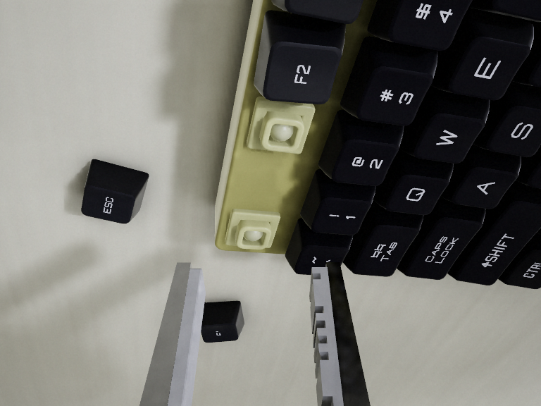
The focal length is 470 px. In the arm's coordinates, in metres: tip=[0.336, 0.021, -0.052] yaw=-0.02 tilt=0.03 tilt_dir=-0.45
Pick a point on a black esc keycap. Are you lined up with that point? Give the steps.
Black esc keycap: at (105, 180)
Spot straight below the gripper: (258, 230)
Error right in the picture ≈ -0.046 m
Error up in the picture ≈ 0.007 m
Picture right, in the arm's axes = (cos(yaw), sin(yaw)) = (cos(-0.02), sin(-0.02)) = (1.000, -0.020)
Picture up, in the arm's axes = (-sin(yaw), cos(yaw)) = (0.020, 1.000)
Move = error right * picture right + error up * picture up = -0.046 * (1.000, -0.020) + 0.007 * (0.020, 1.000) = (-0.046, 0.008) m
Target = tip + move = (0.336, 0.021) + (-0.046, 0.008) = (0.290, 0.029) m
Distance to move = sqrt((-0.046)^2 + 0.008^2) = 0.047 m
Lined up (within 0.02 m)? 0.047 >= 0.02, so no
